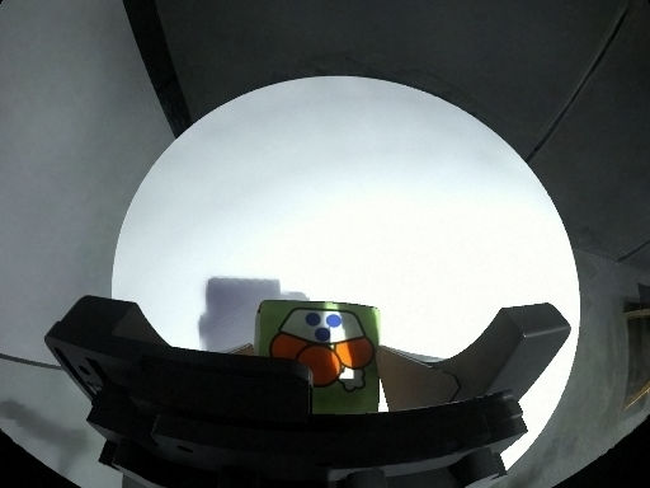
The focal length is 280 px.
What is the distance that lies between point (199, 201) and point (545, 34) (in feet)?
3.294

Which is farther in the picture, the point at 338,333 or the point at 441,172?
the point at 441,172

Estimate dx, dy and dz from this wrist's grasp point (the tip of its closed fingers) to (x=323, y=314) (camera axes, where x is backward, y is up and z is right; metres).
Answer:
(-0.013, 0.020, 0.004)

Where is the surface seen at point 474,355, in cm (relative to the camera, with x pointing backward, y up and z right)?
(-6.3, -3.0, 4.0)

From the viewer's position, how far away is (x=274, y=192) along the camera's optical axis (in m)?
0.494

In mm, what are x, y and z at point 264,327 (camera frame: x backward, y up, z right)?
(-166, -52, -38)

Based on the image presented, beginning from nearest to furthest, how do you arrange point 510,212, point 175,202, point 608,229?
1. point 175,202
2. point 510,212
3. point 608,229

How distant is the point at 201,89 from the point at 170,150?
0.577 meters

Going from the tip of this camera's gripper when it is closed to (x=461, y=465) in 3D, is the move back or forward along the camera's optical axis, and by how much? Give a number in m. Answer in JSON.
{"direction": "back", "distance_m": 0.124}

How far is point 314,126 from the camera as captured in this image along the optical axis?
580mm

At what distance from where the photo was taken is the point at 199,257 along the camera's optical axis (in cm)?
43.1

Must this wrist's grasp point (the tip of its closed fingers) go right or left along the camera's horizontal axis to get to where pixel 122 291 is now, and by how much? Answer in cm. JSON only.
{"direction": "left", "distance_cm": 34.9}

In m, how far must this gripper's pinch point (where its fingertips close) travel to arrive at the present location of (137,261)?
0.422

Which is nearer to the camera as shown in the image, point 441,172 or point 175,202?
point 175,202

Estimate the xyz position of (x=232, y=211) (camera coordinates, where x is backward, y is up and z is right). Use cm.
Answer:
(-47.2, 5.7, -16.3)

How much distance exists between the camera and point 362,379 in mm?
153

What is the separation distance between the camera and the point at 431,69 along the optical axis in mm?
700

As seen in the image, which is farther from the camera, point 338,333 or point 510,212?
point 510,212

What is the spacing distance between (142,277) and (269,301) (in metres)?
0.365

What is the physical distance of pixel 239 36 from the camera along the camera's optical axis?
70.0cm

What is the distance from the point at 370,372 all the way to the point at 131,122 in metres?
1.011

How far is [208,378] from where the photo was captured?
0.125ft

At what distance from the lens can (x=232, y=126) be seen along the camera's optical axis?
572 millimetres

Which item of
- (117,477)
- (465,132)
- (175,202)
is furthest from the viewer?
(117,477)

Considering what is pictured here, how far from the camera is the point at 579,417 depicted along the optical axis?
879 millimetres

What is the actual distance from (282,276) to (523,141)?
1006mm

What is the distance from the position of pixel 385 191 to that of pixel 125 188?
2.800 feet
